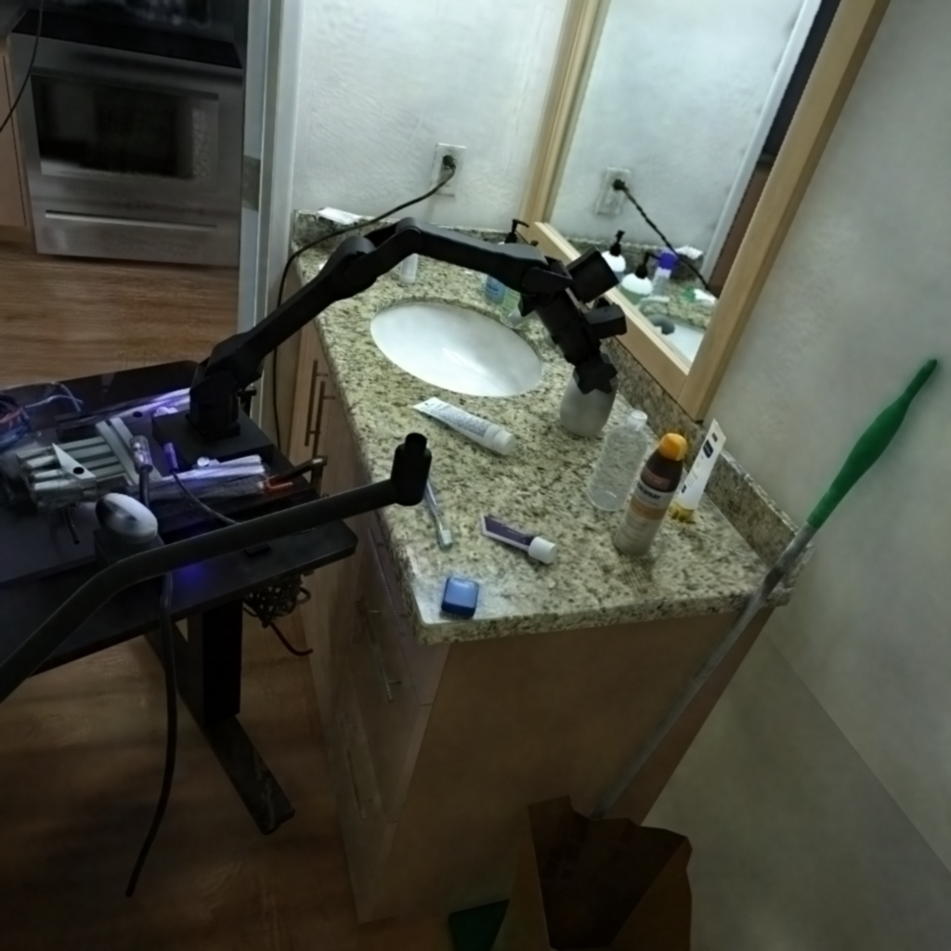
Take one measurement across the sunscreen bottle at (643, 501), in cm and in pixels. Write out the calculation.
Actual span ~ 5.1 cm
Edge pixels: (631, 496), (666, 510)
Span in pixels = sqrt((666 - 631)**2 + (510 - 496)**2) = 38 px
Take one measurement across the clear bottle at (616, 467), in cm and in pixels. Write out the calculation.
Actual span ~ 6.0 cm
Edge pixels: (598, 461), (636, 475)
Span in pixels = sqrt((636 - 598)**2 + (475 - 461)**2) = 40 px
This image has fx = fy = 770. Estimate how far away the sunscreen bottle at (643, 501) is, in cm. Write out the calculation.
Depth = focal length * actual span / span in pixels = 770 * 5.1 / 38 = 103.3 cm
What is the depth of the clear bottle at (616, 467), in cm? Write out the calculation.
Depth = focal length * actual span / span in pixels = 770 * 6.0 / 40 = 115.5 cm
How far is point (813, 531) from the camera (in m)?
1.02
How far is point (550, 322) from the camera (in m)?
1.18
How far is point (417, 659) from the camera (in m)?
1.05
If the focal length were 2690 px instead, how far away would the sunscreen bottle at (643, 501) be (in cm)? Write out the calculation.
Depth = focal length * actual span / span in pixels = 2690 * 5.1 / 38 = 361.0 cm
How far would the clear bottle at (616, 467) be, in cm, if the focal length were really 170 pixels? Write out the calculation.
Depth = focal length * actual span / span in pixels = 170 * 6.0 / 40 = 25.5 cm
